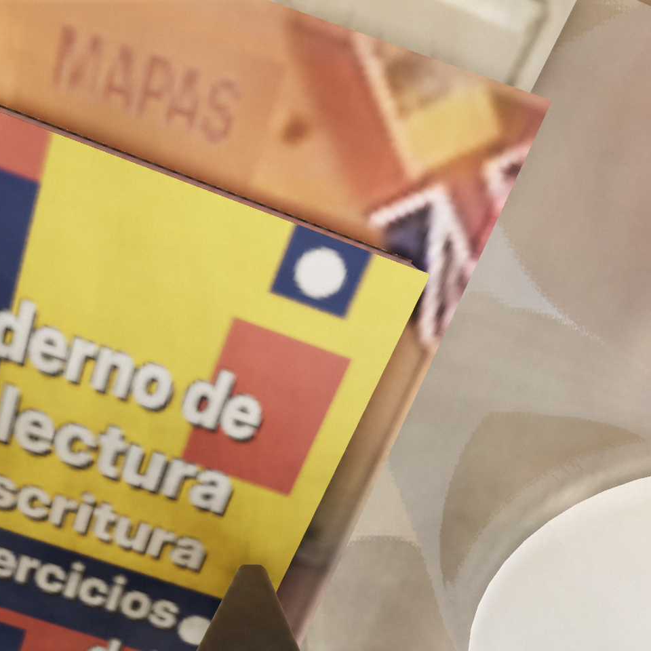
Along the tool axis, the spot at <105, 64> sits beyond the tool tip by 2 cm.
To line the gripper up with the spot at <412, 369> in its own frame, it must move 4 cm up.
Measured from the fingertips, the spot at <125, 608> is 3 cm away.
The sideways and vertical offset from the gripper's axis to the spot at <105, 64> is 3 cm left and 9 cm up.
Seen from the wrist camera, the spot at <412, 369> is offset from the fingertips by 3 cm right.
